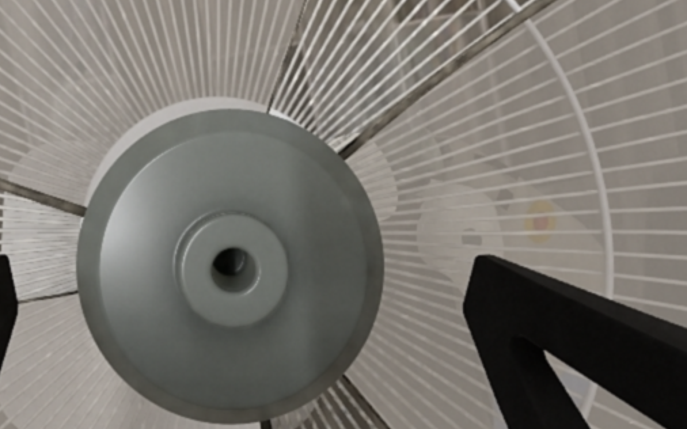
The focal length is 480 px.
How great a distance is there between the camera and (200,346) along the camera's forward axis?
0.10 meters

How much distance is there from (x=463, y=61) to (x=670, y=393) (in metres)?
0.07

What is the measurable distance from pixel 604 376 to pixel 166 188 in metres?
0.07

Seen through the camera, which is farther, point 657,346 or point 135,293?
point 135,293

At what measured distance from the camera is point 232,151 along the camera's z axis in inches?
3.88

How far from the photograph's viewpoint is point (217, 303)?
9.3 cm

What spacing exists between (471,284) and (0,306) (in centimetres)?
8.9

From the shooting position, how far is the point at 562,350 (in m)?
0.08

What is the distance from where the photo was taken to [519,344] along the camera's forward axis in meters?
0.10

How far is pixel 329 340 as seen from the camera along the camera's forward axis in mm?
106

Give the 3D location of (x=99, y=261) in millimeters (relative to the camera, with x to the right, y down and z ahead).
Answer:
(-51, 10, 92)

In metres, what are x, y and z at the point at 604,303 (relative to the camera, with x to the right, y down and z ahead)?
(0.033, 0.011, 0.081)

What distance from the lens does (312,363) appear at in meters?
0.10

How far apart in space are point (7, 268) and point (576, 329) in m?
0.09

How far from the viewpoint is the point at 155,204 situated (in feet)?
0.31

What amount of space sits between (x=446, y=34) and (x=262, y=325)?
1.027 ft

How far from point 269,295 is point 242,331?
0.038ft

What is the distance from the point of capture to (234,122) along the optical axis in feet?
0.33

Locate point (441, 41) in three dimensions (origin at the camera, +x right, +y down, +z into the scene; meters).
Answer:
(0.064, -0.126, 0.361)
